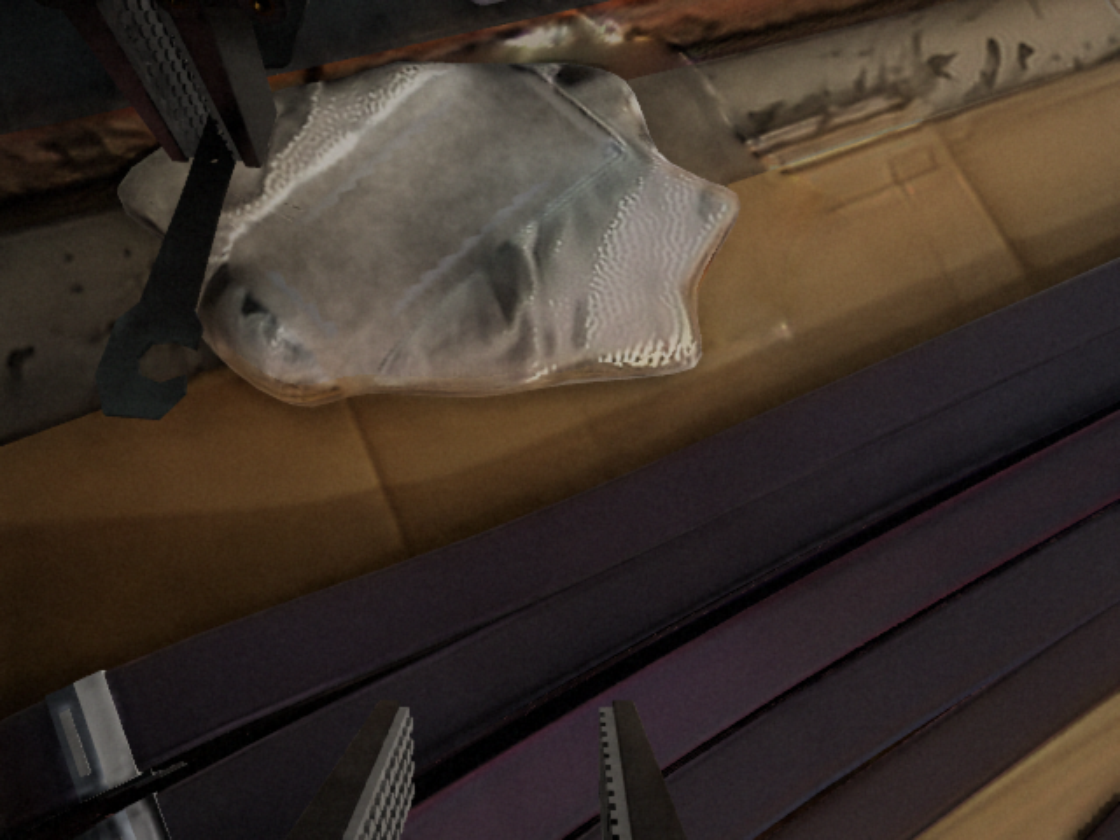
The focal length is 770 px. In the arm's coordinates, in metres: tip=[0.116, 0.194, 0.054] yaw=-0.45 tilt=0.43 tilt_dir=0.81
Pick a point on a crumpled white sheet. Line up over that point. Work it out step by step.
Crumpled white sheet: pixel (466, 209)
Going straight down, the gripper lands at: (483, 714)
Gap right in the picture ≈ -0.013 m
Gap up in the picture ≈ 0.217 m
Picture right, in the arm's axes = (cos(yaw), sin(yaw)) = (cos(-0.45), sin(-0.45)) = (0.900, -0.435)
Picture up, in the arm's axes = (-sin(yaw), cos(yaw)) = (0.435, 0.900)
Move = gap right · picture right + gap up · picture up = -0.013 · (0.900, -0.435) + 0.217 · (0.435, 0.900) = (0.083, 0.201) m
Target = tip + move = (0.116, 0.194) + (0.083, 0.201) = (0.199, 0.395) m
Distance to move = √(0.083² + 0.201²) = 0.217 m
Lined up before the move (within 0.02 m)? 0.217 ≥ 0.02, so no
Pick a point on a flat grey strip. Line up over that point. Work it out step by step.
Flat grey strip: pixel (137, 329)
Going straight down, the gripper lands at: (483, 714)
Gap right in the picture ≈ -0.101 m
Gap up in the picture ≈ 0.107 m
Picture right, in the arm's axes = (cos(yaw), sin(yaw)) = (cos(-0.45), sin(-0.45)) = (0.900, -0.435)
Picture up, in the arm's axes = (-sin(yaw), cos(yaw)) = (0.435, 0.900)
Move = gap right · picture right + gap up · picture up = -0.101 · (0.900, -0.435) + 0.107 · (0.435, 0.900) = (-0.044, 0.140) m
Target = tip + move = (0.116, 0.194) + (-0.044, 0.140) = (0.072, 0.334) m
Distance to move = √((-0.044)² + 0.140²) = 0.147 m
Lined up before the move (within 0.02 m)? 0.147 ≥ 0.02, so no
